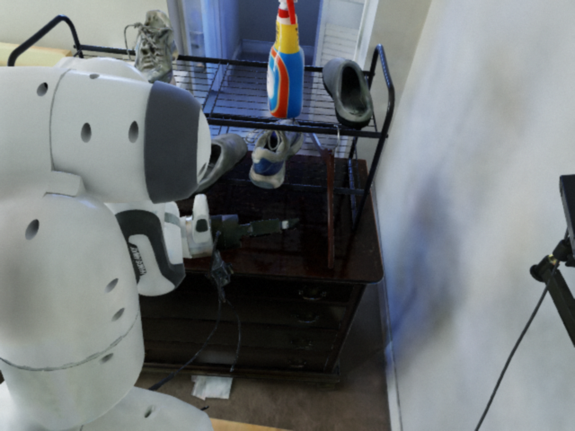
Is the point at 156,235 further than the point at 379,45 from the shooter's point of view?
No

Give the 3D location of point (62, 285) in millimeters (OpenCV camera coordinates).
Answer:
(-149, 47, 255)

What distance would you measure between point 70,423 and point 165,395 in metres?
0.131

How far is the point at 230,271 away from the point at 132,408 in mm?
374

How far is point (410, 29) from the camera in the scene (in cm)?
165.3

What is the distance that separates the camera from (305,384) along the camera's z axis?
154.8cm

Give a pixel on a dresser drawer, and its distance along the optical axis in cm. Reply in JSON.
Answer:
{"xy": [289, 335], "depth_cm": 123.0}

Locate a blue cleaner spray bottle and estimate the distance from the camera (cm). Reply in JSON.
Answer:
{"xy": [283, 90], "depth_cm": 81.0}

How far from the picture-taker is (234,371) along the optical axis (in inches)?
57.09

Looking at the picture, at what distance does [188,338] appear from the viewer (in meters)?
1.273

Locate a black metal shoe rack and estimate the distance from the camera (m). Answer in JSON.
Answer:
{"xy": [365, 193], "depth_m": 0.970}

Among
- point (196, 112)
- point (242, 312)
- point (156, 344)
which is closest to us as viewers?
point (196, 112)

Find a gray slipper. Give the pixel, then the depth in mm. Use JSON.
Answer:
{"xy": [346, 73], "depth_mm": 984}

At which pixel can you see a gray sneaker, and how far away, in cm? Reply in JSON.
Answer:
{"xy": [154, 43], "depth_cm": 89.4}

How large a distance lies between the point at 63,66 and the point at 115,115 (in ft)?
2.681

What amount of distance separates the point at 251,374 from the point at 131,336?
4.034 ft

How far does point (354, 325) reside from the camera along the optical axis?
173.9 cm

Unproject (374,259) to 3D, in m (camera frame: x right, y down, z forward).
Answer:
(0.226, 0.116, 1.007)

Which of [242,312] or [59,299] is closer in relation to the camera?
[59,299]

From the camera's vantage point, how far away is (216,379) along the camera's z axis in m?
1.521

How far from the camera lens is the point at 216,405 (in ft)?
4.832

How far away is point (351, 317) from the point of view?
1128 mm
